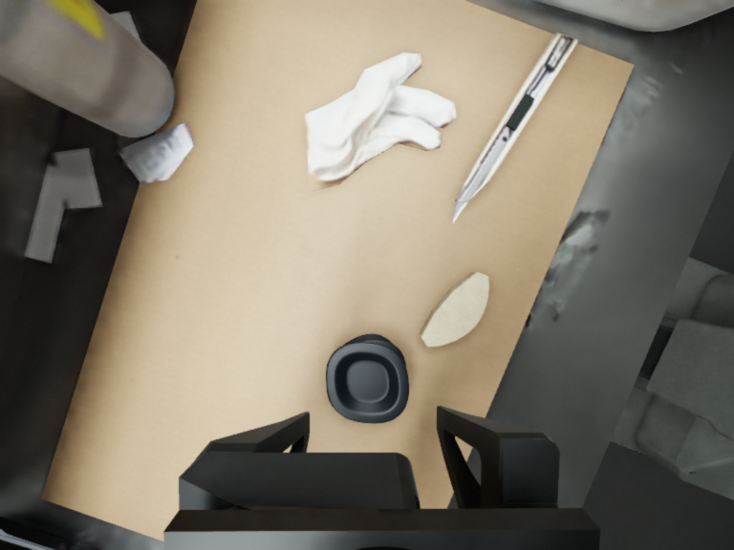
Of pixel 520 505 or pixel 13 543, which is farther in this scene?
pixel 13 543

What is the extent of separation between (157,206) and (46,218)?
0.093 metres

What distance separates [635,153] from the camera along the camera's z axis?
230 millimetres

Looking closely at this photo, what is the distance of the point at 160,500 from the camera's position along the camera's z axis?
25.1 cm

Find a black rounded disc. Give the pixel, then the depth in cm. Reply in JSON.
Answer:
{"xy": [378, 370], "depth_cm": 22.5}

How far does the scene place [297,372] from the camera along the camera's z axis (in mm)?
242

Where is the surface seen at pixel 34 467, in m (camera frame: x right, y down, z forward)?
(-0.289, 0.168, 0.255)

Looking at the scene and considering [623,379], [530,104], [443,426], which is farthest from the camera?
[623,379]

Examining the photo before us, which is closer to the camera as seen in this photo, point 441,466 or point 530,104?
point 530,104

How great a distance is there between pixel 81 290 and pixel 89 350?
0.165 ft

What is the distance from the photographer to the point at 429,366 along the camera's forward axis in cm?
24.0

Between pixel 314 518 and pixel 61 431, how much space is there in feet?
1.043

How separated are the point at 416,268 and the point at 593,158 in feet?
0.524

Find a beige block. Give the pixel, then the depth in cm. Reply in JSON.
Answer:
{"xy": [461, 301], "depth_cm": 22.5}

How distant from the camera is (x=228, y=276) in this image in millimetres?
237

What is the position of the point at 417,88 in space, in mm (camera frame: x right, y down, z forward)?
(38, -142, 223)

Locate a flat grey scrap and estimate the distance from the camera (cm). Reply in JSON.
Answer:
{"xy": [66, 189], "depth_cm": 23.6}

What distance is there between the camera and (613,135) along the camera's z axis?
0.229m

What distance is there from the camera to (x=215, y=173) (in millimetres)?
231

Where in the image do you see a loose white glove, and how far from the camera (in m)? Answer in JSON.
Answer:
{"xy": [393, 112], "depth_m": 0.221}

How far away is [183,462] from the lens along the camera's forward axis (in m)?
0.249
